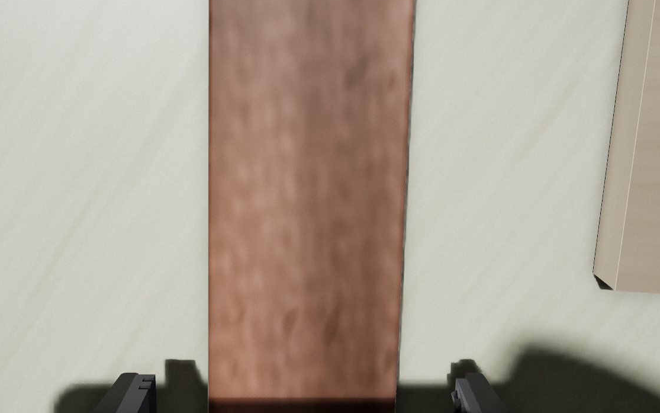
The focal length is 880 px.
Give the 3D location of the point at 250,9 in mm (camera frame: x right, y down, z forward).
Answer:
(-15, -38, 170)

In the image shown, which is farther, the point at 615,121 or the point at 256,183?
the point at 615,121

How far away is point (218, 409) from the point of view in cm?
18.5

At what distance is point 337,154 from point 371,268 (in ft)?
0.081

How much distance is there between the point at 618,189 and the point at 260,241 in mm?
83

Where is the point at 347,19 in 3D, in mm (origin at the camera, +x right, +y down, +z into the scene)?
(3, -36, 171)

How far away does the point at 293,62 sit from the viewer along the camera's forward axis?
0.172 metres

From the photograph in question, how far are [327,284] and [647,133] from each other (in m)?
0.077

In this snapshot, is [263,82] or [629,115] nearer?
[263,82]

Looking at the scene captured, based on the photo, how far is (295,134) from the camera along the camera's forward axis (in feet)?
0.573

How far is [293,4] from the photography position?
17.0cm

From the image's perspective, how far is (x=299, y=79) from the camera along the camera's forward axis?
0.567ft

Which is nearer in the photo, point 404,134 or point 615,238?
point 404,134

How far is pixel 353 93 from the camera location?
174 mm

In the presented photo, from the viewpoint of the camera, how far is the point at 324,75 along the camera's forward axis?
0.173 meters

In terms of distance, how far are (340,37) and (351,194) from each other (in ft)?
0.102

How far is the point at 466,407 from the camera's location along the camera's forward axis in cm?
17.0

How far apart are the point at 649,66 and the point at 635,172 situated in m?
0.023

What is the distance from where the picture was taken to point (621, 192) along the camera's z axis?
197mm

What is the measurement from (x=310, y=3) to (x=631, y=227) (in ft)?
0.283

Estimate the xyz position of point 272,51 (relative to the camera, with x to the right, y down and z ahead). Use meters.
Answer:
(-0.011, -0.030, 0.172)
